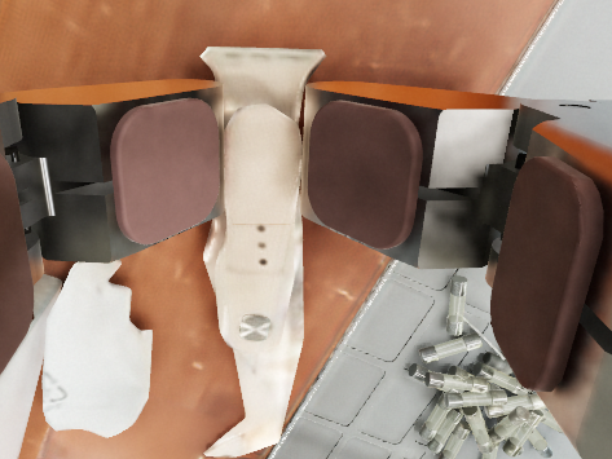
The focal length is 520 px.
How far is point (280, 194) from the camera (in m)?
0.14
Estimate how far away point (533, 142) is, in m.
0.08
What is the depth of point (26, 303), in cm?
8.2
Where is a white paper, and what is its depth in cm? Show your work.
Location: (100, 351)
Endpoints: (45, 344), (151, 350)
Apparent size = √((151 - 45)² + (350 - 344)²) = 106 px
True size ≈ 3.4 cm
Distance from the camera = focal length · true size / apparent size = 520 · 3.4 / 106 = 16.7 cm
